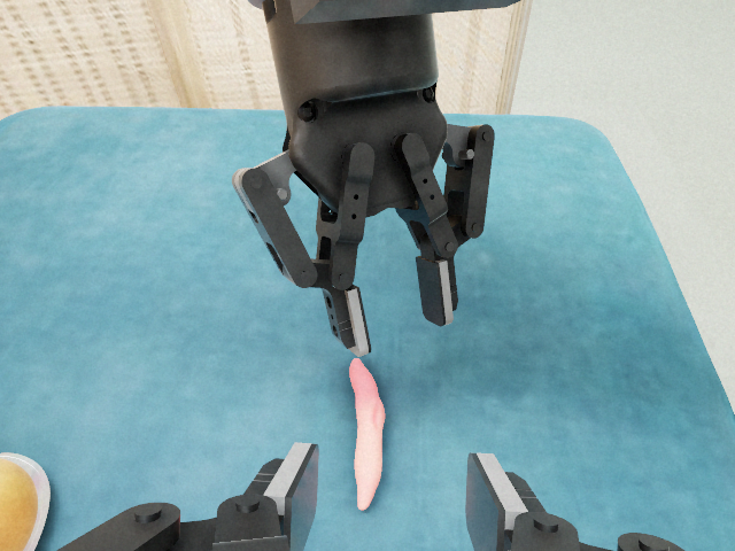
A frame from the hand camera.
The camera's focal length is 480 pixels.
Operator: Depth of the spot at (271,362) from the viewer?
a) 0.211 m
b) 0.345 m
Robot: b)
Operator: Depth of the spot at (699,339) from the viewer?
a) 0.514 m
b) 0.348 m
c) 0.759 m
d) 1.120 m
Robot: b)
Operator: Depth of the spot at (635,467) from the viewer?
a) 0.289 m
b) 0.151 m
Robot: a)
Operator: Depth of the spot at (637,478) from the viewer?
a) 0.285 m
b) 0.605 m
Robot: a)
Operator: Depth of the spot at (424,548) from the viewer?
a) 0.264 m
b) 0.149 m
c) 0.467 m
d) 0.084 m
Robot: a)
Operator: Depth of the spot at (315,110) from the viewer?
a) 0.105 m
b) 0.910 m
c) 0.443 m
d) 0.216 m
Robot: d)
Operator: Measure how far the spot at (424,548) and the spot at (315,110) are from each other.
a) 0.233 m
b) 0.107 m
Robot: a)
